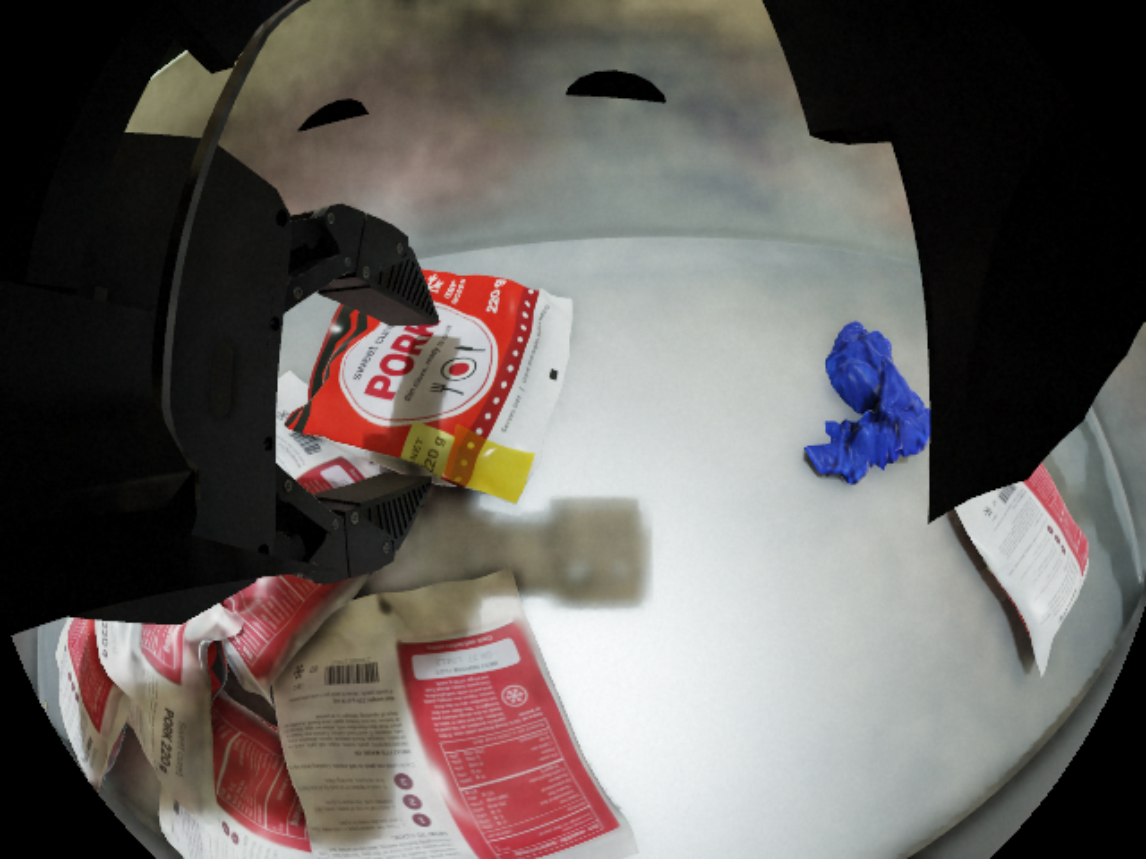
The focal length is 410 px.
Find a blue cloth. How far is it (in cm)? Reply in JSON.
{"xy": [853, 453], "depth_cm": 20.4}
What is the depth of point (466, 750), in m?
0.126
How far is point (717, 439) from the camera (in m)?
0.219
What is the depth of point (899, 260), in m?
0.302
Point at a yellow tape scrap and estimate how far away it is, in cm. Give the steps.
Location: (487, 473)
Endpoints: (450, 451), (526, 479)
Size in the image = √((526 − 450)² + (479 − 451)²) = 81 px
True size ≈ 4.1 cm
Distance = focal length × true size / size in the image = 410 × 4.1 / 81 = 20.8 cm
